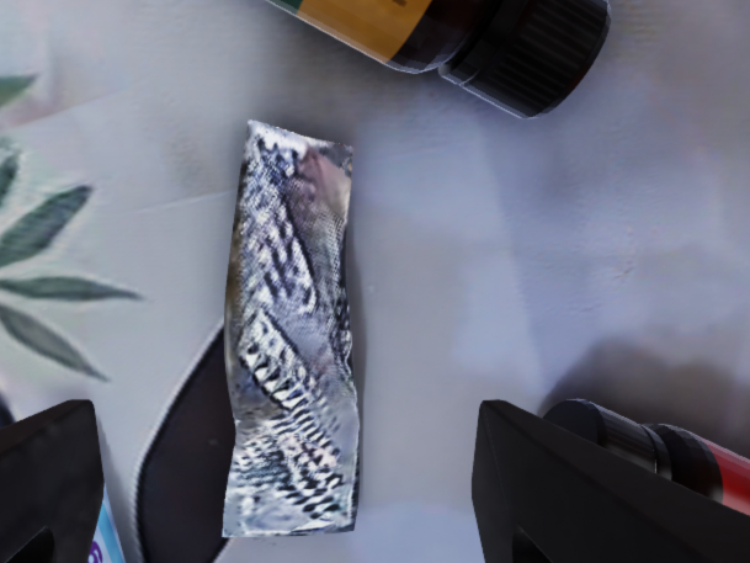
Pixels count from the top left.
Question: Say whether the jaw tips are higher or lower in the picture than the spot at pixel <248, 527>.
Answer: higher

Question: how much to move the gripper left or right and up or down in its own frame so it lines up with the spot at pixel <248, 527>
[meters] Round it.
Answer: left 0.01 and down 0.05

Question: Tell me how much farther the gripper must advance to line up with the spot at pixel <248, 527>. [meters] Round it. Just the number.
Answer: 0.04

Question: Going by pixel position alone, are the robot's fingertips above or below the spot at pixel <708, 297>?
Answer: below

